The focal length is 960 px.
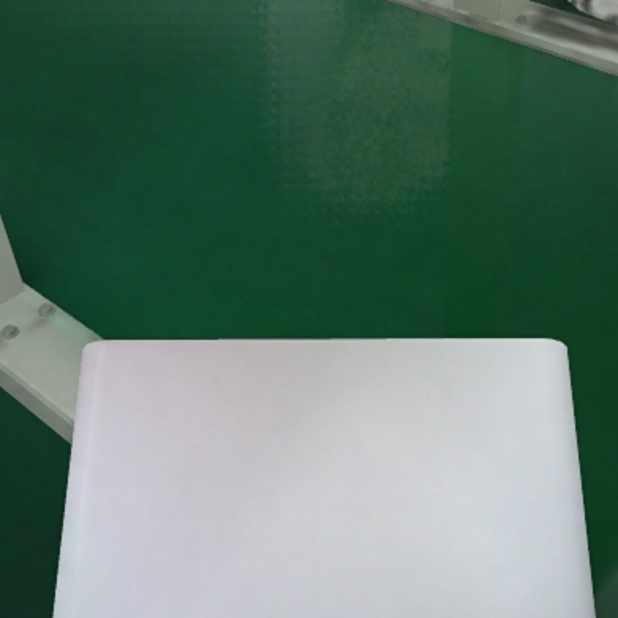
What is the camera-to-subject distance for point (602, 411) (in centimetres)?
40.7

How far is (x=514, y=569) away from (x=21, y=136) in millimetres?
573

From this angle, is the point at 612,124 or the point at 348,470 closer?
the point at 348,470

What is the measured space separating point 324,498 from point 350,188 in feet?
1.52

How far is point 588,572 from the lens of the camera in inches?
3.68

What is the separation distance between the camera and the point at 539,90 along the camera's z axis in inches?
24.68

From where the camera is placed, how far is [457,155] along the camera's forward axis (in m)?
0.57

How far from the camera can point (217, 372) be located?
0.336ft

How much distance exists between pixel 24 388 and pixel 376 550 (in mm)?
372

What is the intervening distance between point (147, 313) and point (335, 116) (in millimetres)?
211

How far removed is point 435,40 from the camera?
2.267ft

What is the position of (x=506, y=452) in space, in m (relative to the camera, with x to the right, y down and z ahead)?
(0.020, 0.015, 0.098)

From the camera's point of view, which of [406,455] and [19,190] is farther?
[19,190]

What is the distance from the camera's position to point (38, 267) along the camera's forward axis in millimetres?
506

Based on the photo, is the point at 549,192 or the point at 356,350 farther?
the point at 549,192

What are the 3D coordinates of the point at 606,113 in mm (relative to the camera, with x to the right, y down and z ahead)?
(185, -122, 601)

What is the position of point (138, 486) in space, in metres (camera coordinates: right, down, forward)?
(-0.017, 0.018, 0.097)

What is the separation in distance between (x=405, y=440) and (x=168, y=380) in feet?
0.09

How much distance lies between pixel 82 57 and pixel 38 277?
0.833ft

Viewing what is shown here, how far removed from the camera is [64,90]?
65.8cm

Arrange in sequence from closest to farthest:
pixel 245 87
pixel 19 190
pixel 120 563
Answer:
pixel 120 563 < pixel 19 190 < pixel 245 87

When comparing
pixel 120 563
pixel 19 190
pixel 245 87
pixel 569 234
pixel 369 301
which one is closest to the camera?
pixel 120 563

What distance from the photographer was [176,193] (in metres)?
0.55
